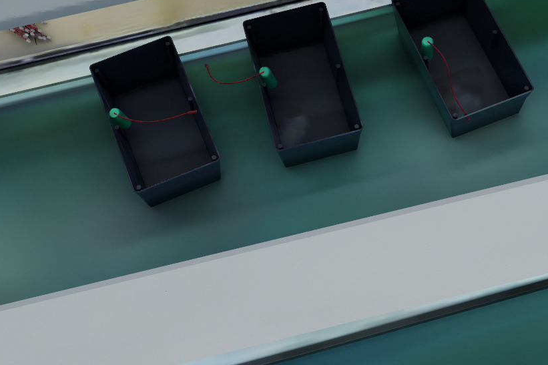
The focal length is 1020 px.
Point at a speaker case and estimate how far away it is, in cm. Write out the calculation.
Pixel: (464, 97)
Opposite edges: (419, 73), (502, 31)
Size in pixels = √((502 - 419)² + (73 - 31)²) = 93 px
Real size ≈ 16.3 cm
Depth = focal length × real size / size in pixels = 1020 × 16.3 / 93 = 178.8 cm
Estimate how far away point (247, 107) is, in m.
1.85
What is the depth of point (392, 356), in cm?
162.4
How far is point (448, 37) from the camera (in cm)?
189.0
